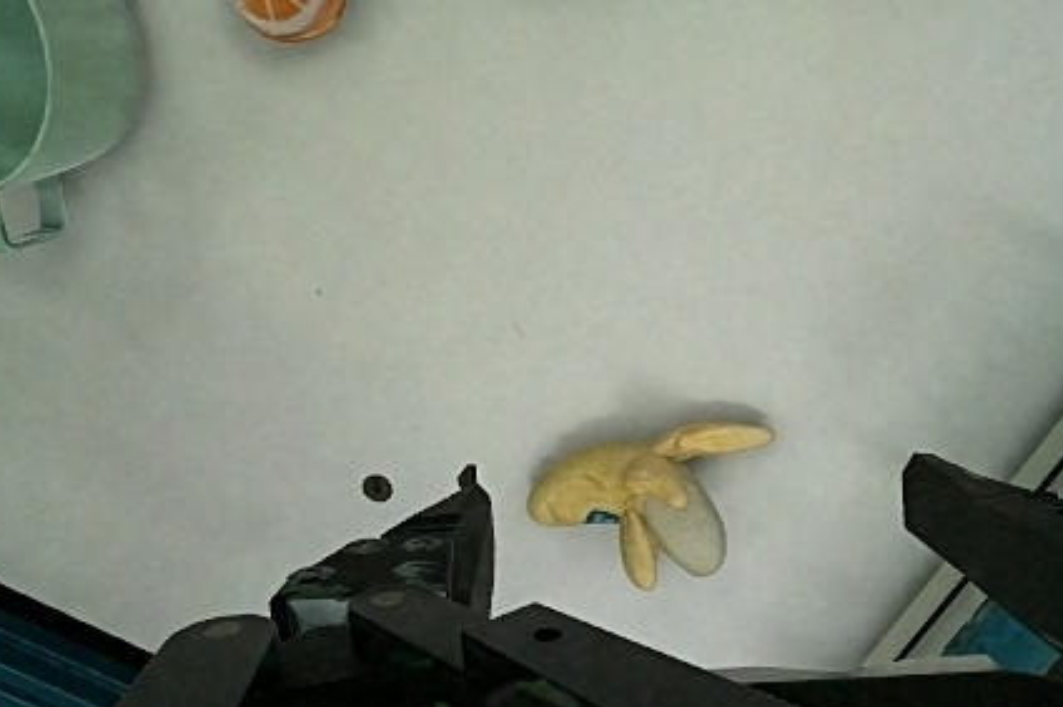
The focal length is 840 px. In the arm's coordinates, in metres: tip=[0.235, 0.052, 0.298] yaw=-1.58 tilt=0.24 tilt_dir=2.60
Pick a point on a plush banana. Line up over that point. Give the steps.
Plush banana: pixel (678, 512)
Going straight down, the gripper lands at: (672, 250)
Offset right in the picture ≈ -0.001 m
Offset up in the picture ≈ -0.123 m
Picture right, in the arm's axes = (cos(yaw), sin(yaw)) = (cos(-1.58), sin(-1.58)) = (-0.009, -1.000)
Picture up, in the arm's axes = (-sin(yaw), cos(yaw)) = (1.000, -0.009)
Move = offset right · picture right + offset up · picture up = -0.001 · (-0.009, -1.000) + (-0.123) · (1.000, -0.009) = (-0.123, 0.002) m
Goal = tip + move = (0.235, 0.052) + (-0.123, 0.002) = (0.112, 0.054) m
Distance to move = √((-0.123)² + 0.002²) = 0.123 m
Already lined up (within 0.02 m)? 0.123 ≥ 0.02, so no
